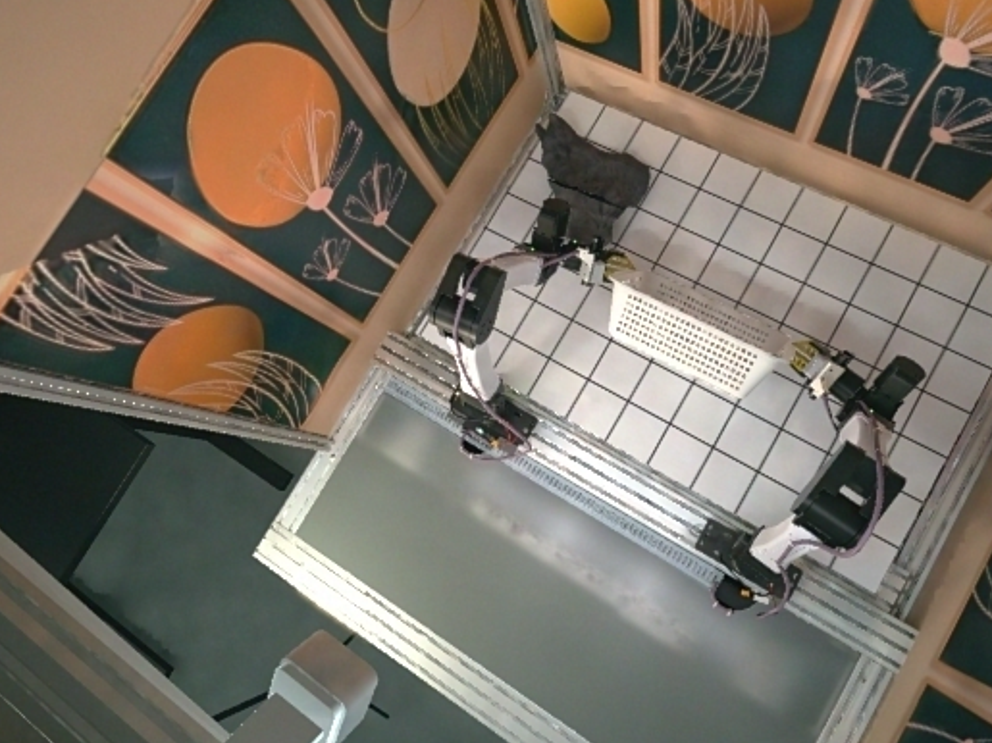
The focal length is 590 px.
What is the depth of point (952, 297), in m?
1.20
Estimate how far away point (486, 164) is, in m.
1.41
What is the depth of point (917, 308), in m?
1.21
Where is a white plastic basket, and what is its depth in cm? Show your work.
Position in the image: (754, 370)
Edges: (612, 292), (770, 371)
Size in the image = √((770 − 612)² + (371 − 292)²) = 177 px
True size ≈ 30.5 cm
Distance from the camera = focal length × true size / size in the image = 590 × 30.5 / 177 = 101.7 cm
